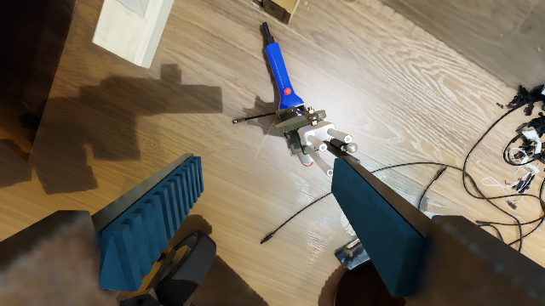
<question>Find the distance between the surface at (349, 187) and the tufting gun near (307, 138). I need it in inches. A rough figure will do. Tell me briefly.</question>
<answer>Around 6 inches, point to point.</answer>
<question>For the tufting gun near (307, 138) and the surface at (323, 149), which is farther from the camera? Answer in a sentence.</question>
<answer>The tufting gun near (307, 138) lies farther out.</answer>
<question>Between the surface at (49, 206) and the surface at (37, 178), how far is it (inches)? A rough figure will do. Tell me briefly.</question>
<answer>Looks like 3 inches.</answer>
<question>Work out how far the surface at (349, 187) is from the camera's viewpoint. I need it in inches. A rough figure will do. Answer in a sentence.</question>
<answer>It's 3 inches away.</answer>
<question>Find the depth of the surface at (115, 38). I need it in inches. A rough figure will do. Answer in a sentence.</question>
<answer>The surface at (115, 38) sits about 14 inches away.</answer>
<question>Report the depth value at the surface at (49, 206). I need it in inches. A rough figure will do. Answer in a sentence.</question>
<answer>That's 18 inches.</answer>
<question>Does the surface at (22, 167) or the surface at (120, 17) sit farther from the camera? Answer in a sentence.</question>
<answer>My answer is the surface at (22, 167).</answer>
